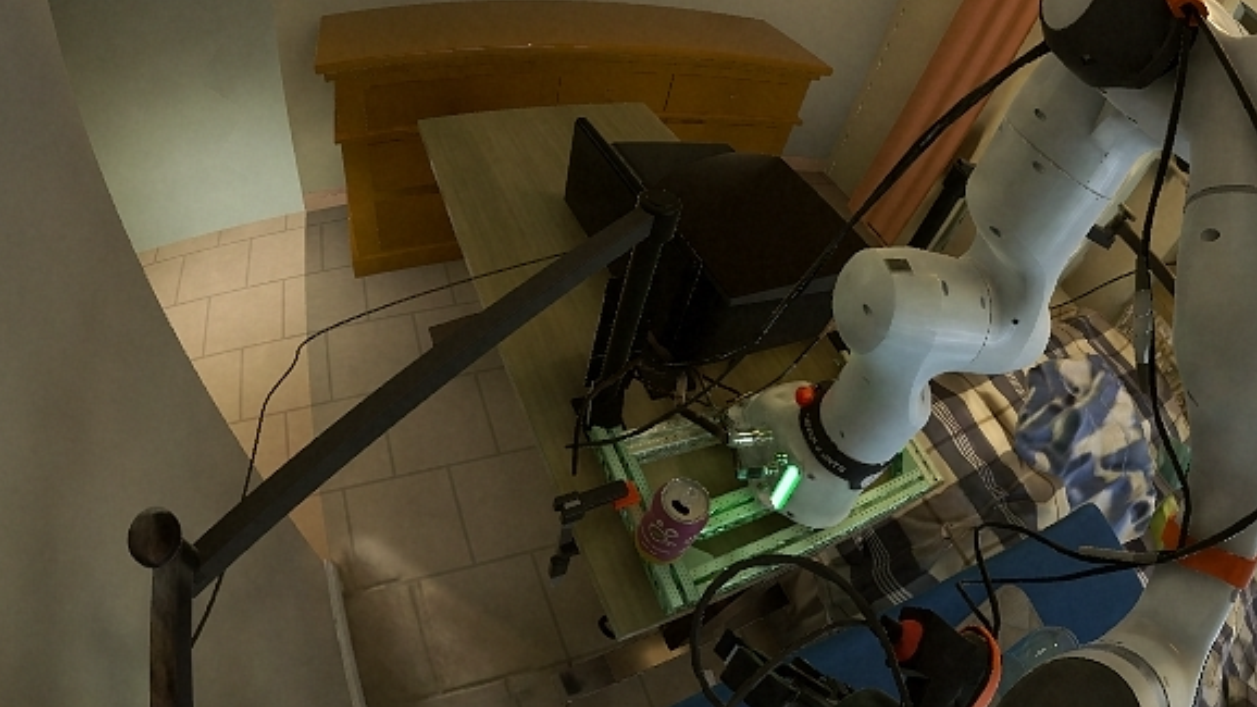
Along the camera's viewing axis, the purple soda can at (681, 525) is 0.58m out.
To fit around the purple soda can at (681, 525), the fingers should spread 0.06m.
